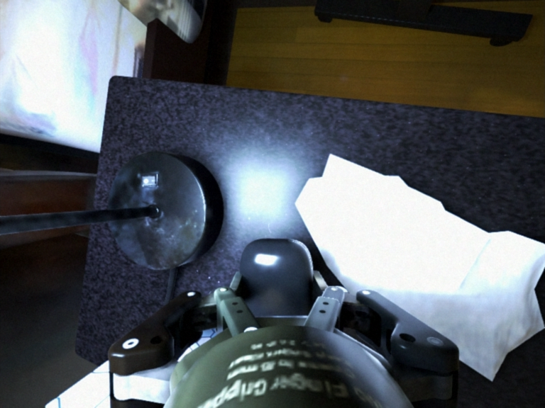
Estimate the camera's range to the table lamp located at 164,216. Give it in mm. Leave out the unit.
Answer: 218
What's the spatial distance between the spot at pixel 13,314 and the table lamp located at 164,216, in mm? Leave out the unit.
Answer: 605
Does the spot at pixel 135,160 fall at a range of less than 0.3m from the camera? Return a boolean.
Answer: True
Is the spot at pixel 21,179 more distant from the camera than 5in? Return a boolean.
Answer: True
